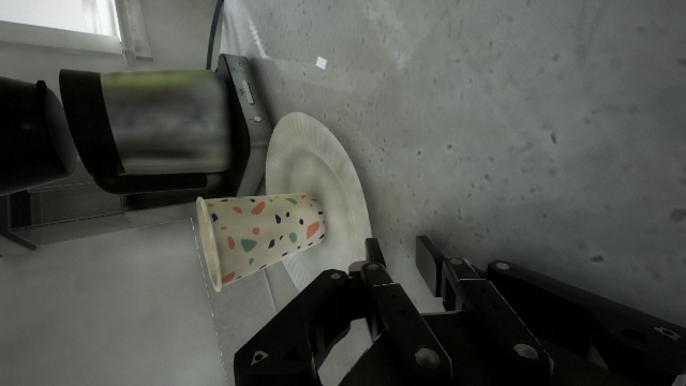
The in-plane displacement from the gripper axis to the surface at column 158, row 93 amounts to 0.255 meters left and 0.126 meters up.
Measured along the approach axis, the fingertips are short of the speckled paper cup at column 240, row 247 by 0.048 meters.
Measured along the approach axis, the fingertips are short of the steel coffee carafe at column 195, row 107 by 0.194 meters.
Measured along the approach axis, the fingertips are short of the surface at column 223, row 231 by 0.045 meters.
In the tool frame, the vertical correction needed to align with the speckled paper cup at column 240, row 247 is 0.018 meters down.
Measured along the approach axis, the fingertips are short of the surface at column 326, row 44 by 0.093 meters.
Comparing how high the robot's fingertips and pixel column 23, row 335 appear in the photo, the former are higher.
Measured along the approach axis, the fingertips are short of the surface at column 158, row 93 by 0.181 meters.
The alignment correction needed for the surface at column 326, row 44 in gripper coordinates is 0.046 meters left and 0.153 meters up.
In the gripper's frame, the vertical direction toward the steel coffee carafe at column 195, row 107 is up.
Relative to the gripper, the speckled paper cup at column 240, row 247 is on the left.
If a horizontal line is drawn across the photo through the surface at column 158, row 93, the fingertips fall below it.
